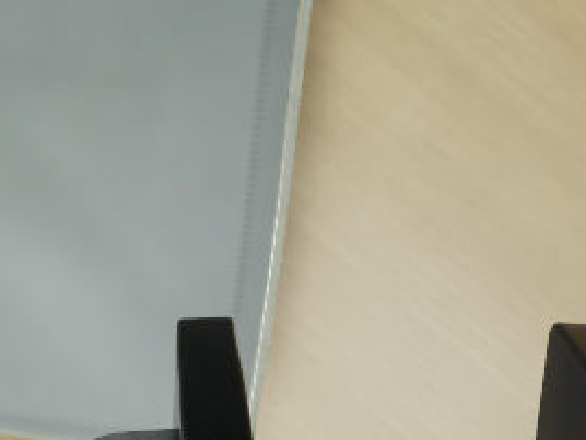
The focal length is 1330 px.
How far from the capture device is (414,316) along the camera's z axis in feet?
0.954

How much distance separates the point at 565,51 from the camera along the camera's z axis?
27.0cm

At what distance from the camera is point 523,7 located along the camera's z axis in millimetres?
268

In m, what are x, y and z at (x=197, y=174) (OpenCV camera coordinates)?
(-0.020, -0.010, 0.275)

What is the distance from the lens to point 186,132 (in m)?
0.272

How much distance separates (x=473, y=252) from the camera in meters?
0.285

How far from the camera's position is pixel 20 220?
0.279 m

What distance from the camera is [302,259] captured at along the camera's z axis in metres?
0.289

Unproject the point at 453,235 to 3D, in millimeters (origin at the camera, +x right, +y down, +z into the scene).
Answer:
(33, 3, 284)

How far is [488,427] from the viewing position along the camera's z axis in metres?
0.298

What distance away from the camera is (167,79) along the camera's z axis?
0.268m

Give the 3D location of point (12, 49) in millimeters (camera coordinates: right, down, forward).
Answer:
(-57, -35, 267)

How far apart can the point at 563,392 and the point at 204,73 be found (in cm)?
12.5
